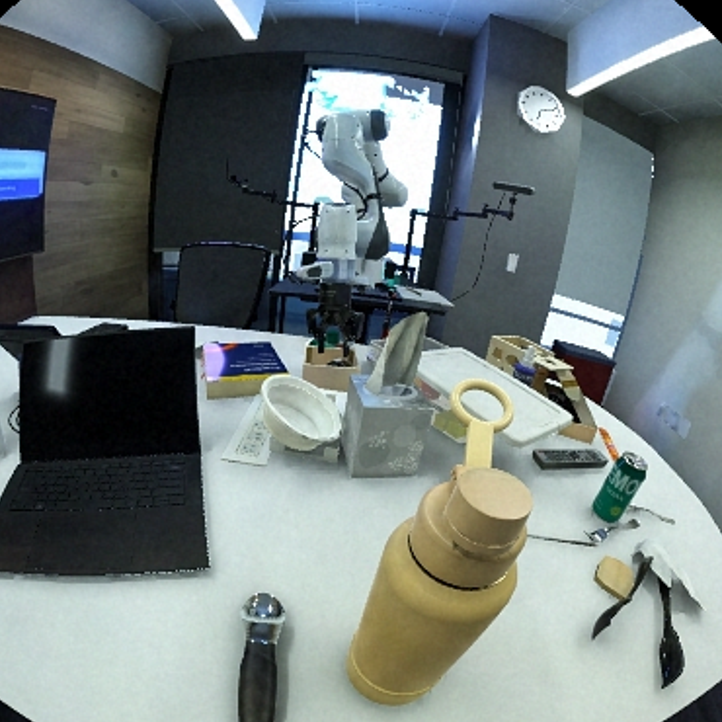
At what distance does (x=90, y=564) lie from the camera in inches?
10.91

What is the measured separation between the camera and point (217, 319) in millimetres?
1352

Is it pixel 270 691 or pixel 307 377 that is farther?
pixel 307 377

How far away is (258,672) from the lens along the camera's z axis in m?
0.214

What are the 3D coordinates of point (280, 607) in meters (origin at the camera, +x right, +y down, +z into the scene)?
(-0.084, 0.255, 0.302)

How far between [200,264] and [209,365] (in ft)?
2.692

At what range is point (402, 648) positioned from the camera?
17.3 centimetres

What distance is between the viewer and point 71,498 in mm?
356

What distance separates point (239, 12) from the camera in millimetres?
1158

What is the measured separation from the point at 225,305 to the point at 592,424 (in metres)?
1.327

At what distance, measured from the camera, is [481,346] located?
2.251m

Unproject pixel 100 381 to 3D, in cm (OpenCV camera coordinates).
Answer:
(-43.2, 2.2, 48.3)

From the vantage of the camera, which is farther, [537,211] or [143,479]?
[537,211]

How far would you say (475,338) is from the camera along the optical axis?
2233 mm

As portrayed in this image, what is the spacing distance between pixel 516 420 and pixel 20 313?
1861 millimetres

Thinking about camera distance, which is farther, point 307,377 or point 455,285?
point 455,285

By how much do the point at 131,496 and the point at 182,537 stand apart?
11.1 cm
